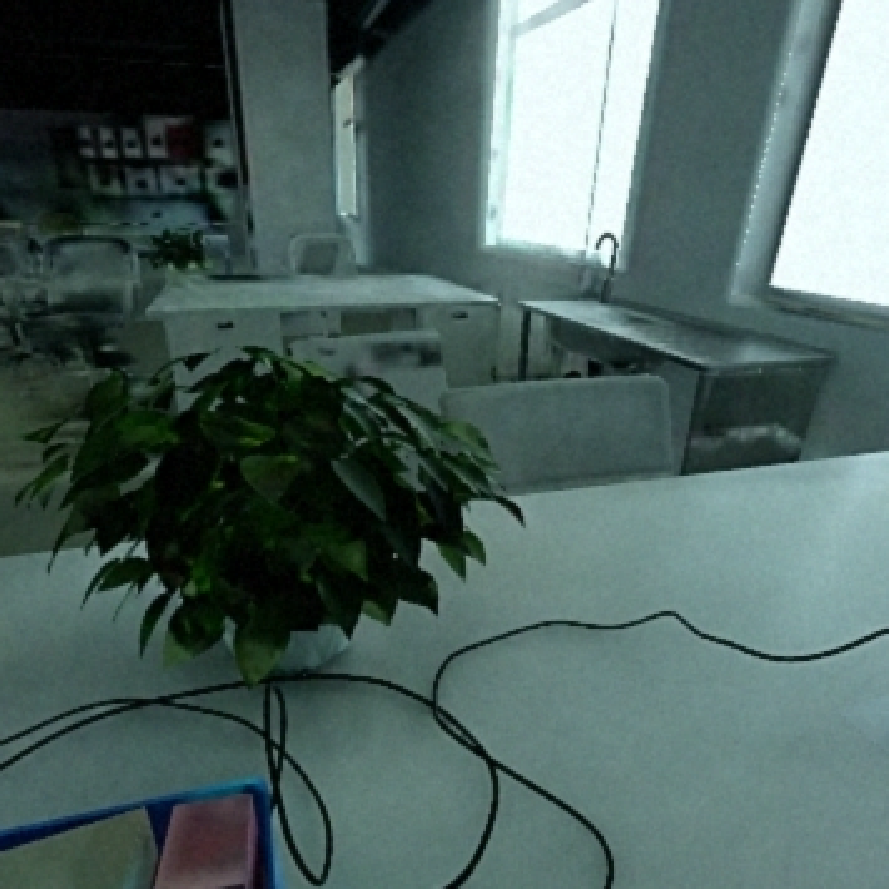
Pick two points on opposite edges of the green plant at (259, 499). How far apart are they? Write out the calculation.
Actual size: about 37.5 cm
Opposite edges: (97, 571), (445, 418)
Apparent size = sqrt((445 - 97)^2 + (571 - 418)^2) = 380 px
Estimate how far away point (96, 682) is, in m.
0.620
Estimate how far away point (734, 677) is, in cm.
64.2
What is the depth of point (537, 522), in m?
0.941
